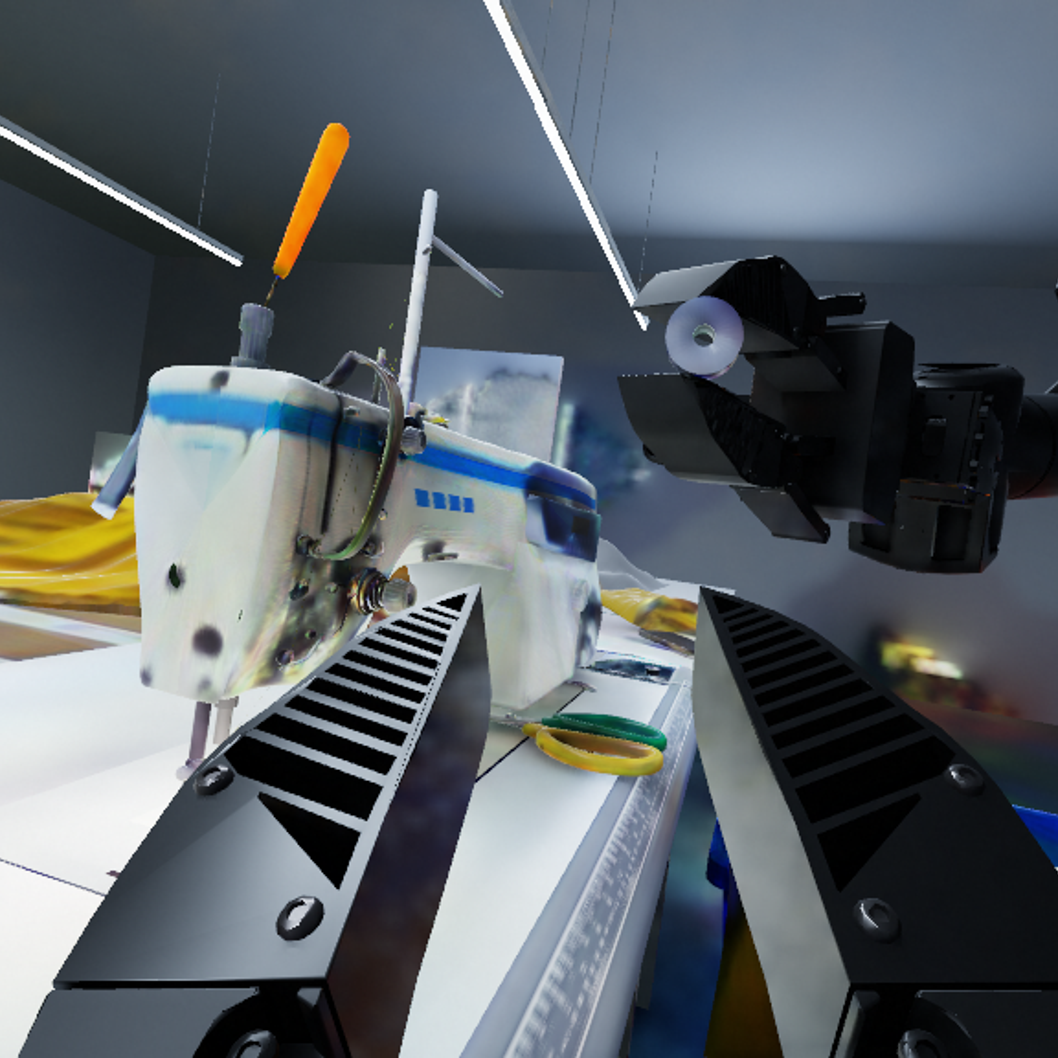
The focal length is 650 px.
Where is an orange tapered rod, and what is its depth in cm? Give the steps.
Pixel: (318, 171)
Endpoints: (282, 277), (341, 125)
Size in the image = √((341 − 282)² + (277 − 125)²) = 163 px
Real size ≈ 7.9 cm
Depth = focal length × real size ÷ size in the image = 650 × 7.9 ÷ 163 = 31.5 cm
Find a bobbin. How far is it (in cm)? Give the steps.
Pixel: (678, 348)
Endpoints: (694, 376), (714, 297)
Size in the image = √((714 − 694)² + (376 − 297)²) = 81 px
Real size ≈ 2.1 cm
Depth = focal length × real size ÷ size in the image = 650 × 2.1 ÷ 81 = 16.9 cm
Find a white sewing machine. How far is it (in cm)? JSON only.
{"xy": [243, 454], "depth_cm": 29.2}
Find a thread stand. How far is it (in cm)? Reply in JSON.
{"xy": [410, 327], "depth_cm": 92.9}
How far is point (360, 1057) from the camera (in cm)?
5.9
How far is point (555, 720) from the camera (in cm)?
52.7
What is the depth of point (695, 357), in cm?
17.4
